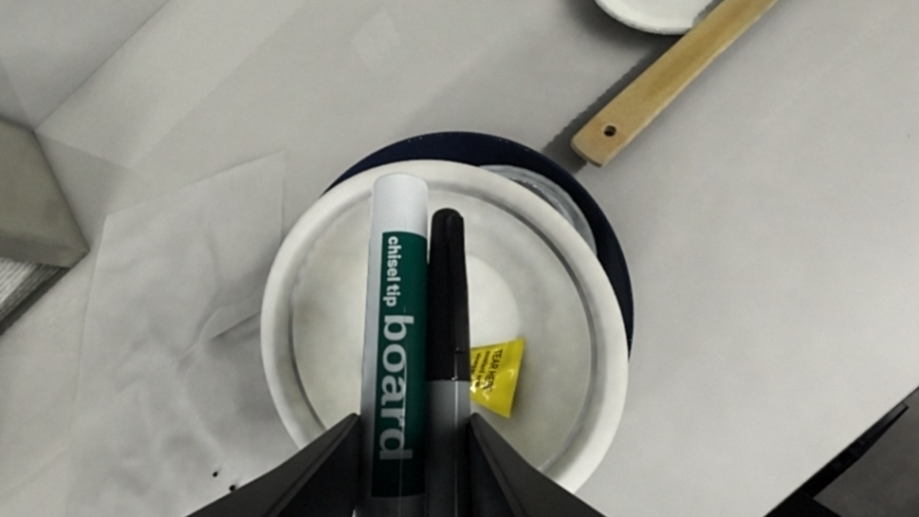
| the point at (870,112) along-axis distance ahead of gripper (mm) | 167 |
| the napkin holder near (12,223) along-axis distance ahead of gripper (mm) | 207 |
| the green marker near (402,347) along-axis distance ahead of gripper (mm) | 9 |
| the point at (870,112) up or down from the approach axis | up |
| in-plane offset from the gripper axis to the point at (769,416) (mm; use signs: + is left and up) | [-177, -94] |
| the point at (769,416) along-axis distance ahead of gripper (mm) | 68 |
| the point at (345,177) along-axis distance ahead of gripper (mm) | 148 |
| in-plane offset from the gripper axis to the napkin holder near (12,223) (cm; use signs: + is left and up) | [31.4, -6.0] |
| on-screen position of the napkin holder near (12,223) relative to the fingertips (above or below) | above |
